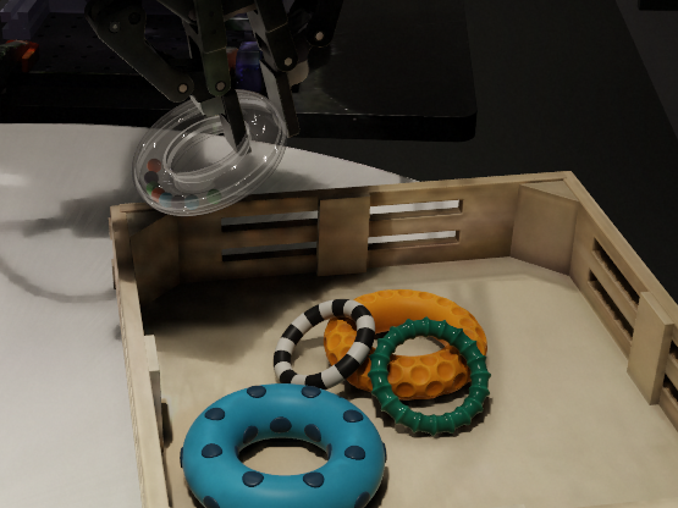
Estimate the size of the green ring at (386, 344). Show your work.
Actual span ≈ 6.1 cm
Opposite edges: (384, 336), (473, 417)
Apparent span = √((473 − 384)² + (417 − 336)²) = 120 px
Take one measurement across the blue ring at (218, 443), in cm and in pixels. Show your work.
Actual span ≈ 9.7 cm
Opposite edges: (179, 459), (386, 459)
Apparent span = 386 − 179 = 207 px
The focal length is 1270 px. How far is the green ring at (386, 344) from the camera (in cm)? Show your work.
Depth = focal length × actual span / apparent span = 1270 × 6.1 / 120 = 64.6 cm
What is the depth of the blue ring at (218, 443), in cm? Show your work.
Depth = focal length × actual span / apparent span = 1270 × 9.7 / 207 = 59.5 cm
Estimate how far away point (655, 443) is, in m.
0.638
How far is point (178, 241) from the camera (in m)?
0.751
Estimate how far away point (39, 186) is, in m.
0.878
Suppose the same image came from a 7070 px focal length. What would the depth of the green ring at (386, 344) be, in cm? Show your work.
Depth = focal length × actual span / apparent span = 7070 × 6.1 / 120 = 359.4 cm
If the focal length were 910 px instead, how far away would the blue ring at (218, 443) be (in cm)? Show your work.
Depth = focal length × actual span / apparent span = 910 × 9.7 / 207 = 42.6 cm
